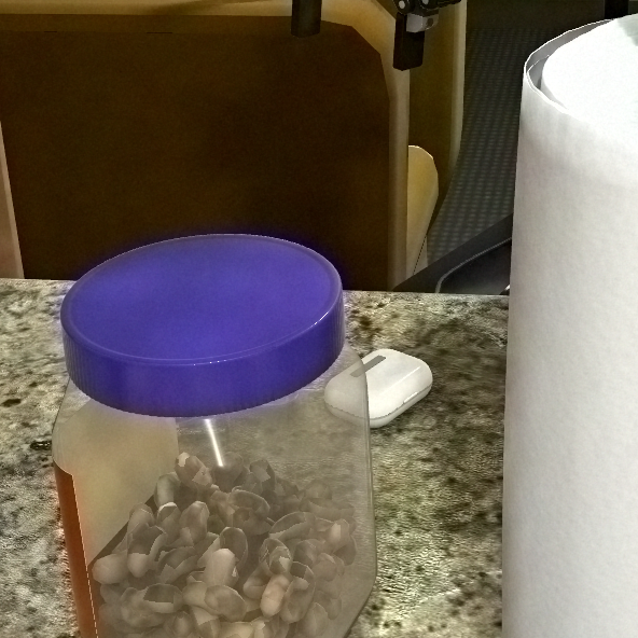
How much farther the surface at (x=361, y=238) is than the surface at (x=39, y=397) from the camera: 1018 millimeters.
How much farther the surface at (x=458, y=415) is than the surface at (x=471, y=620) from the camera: 149 millimeters.
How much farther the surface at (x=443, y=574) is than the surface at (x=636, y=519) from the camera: 204 millimeters.
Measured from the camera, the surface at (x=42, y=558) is 726 millimeters away.
